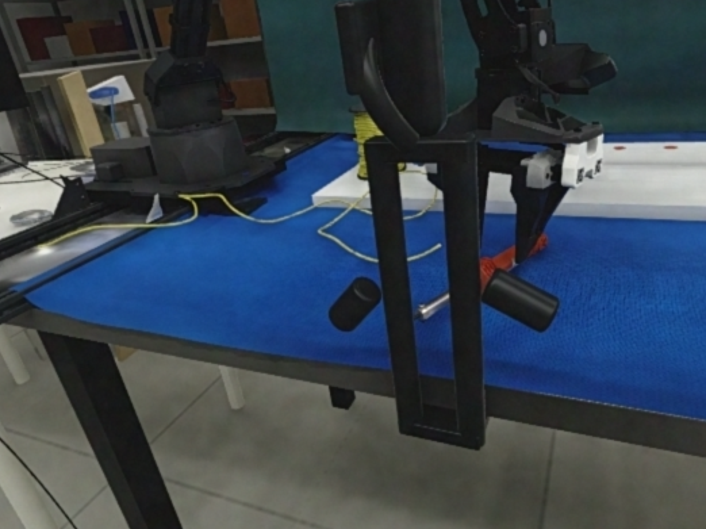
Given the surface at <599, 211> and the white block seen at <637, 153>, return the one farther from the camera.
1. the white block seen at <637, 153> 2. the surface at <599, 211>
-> 1.
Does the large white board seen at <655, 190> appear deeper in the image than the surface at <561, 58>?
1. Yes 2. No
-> 1.
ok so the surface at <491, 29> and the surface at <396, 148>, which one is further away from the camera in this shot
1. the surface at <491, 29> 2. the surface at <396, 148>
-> 1.
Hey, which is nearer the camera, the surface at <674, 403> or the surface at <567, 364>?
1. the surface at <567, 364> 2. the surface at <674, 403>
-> 2.
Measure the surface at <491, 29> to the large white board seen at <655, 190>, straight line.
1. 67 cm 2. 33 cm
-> 2.
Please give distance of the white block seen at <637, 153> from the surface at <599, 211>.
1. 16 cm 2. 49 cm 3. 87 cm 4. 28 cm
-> 1.
